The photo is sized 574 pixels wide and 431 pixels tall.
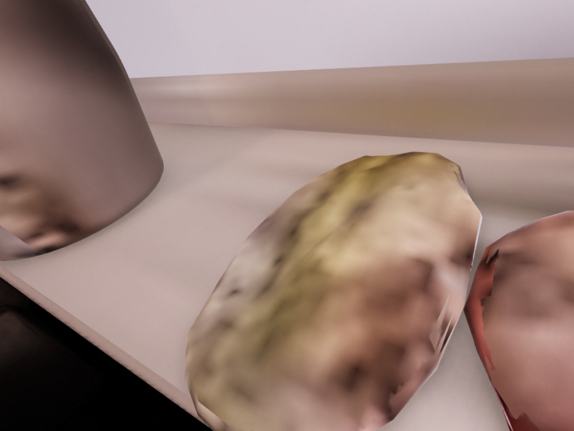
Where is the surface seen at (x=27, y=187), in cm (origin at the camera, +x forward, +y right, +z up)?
(10.1, -7.9, 0.9)

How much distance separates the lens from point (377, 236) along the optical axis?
6.6cm

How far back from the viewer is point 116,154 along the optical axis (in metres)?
0.117

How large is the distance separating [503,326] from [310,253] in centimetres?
4.2

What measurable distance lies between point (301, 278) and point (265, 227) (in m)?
0.032

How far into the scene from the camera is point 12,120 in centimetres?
9.2

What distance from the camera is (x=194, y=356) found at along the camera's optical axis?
0.065 metres

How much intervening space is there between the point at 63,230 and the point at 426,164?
0.125m

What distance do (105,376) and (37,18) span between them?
4.228 ft

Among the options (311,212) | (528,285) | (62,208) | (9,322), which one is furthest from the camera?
(9,322)

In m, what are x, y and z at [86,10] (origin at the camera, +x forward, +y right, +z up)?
(0.110, -0.068, 0.071)

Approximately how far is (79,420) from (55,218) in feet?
4.007

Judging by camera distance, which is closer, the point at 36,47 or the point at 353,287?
the point at 353,287

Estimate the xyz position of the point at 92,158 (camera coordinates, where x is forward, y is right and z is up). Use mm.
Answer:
(110, -66, 20)

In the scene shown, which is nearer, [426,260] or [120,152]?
[426,260]

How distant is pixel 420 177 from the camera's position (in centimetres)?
7.9

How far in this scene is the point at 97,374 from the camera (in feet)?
3.321

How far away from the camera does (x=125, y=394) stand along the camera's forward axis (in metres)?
1.018

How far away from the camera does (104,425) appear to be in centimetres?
95.7

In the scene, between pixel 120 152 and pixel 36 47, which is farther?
pixel 120 152

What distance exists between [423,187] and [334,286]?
37mm

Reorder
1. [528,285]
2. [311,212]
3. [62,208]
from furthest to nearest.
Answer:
[62,208] → [311,212] → [528,285]

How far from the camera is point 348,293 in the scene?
2.27 inches
